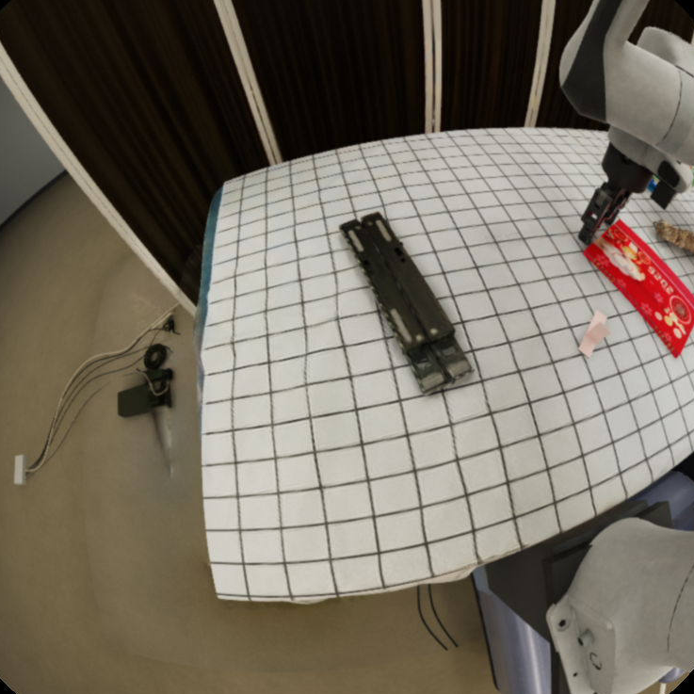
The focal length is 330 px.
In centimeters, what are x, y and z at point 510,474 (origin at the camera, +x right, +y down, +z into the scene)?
(16.6, 12.9, 28.9)

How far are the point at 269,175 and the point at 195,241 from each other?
1.932 feet

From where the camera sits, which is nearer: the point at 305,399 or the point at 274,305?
the point at 305,399

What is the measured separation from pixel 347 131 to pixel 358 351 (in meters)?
0.878

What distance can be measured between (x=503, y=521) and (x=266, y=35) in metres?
1.126

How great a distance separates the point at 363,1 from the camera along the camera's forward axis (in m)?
0.511

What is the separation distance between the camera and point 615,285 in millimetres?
356

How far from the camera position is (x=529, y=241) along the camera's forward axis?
40.8cm

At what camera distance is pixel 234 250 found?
1.561 feet

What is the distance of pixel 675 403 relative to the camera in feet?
0.897

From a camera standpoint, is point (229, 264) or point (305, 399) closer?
point (305, 399)

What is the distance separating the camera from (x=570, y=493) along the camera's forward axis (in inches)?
10.47

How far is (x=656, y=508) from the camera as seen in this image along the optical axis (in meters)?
0.214

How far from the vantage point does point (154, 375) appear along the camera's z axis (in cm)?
122.8

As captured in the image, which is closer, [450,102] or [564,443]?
[564,443]

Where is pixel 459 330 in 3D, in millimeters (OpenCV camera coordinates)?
(129, -18, 365)

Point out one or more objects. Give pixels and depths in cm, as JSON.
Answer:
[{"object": "red calendar", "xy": [663, 314], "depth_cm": 31.6}, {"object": "black rectangular bracket", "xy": [405, 312], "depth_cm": 36.7}, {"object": "dark box", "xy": [140, 399], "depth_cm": 117.2}]

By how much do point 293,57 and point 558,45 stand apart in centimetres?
97.7
